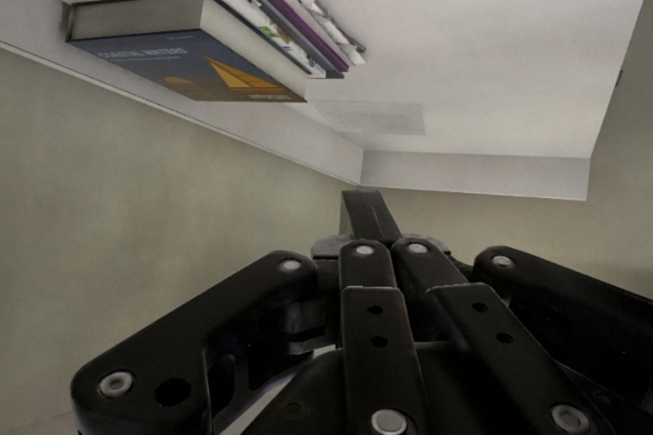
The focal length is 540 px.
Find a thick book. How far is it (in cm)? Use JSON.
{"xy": [216, 68], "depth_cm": 62.9}
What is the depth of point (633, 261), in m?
1.274
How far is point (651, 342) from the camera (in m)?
0.099
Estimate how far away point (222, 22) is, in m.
0.549
